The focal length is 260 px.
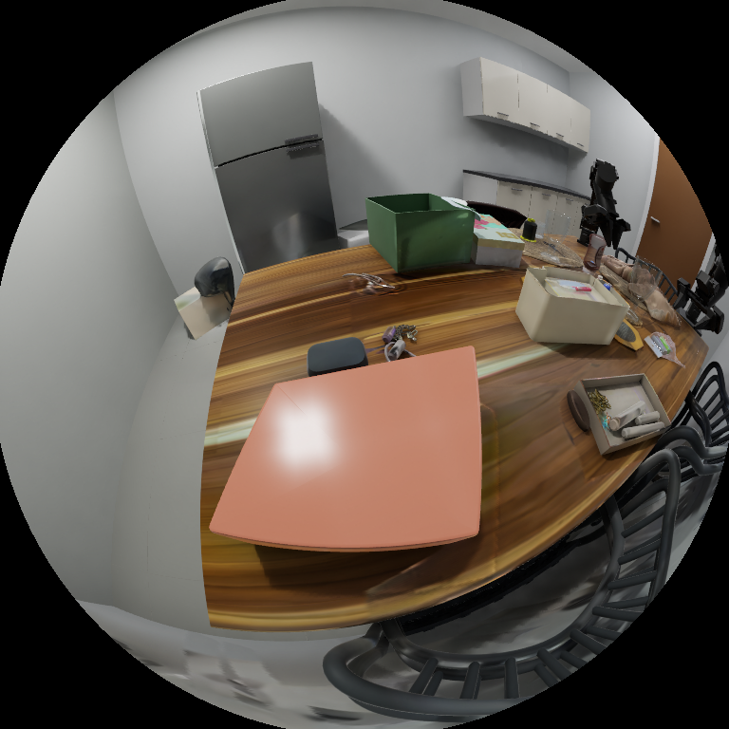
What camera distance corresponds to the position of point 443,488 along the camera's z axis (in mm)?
175

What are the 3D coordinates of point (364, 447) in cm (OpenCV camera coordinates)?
(0.0, 6.9, 20.6)

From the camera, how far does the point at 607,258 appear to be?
1.962ft

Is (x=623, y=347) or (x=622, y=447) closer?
(x=622, y=447)

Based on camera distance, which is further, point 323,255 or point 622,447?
point 323,255

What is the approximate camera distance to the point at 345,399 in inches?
9.57

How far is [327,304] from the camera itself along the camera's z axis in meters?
0.518

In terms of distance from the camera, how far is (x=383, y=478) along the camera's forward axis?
18.6cm

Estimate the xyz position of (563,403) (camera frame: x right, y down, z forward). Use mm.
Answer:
(294, 58, 298)

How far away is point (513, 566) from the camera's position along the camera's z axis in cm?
17.5

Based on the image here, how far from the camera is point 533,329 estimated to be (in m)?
0.381

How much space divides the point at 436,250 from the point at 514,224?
847mm

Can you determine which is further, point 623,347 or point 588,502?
point 623,347

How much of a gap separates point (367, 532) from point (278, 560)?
13.6cm

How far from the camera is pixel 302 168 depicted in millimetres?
1212

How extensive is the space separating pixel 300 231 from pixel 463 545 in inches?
69.46

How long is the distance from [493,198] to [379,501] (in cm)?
259.3
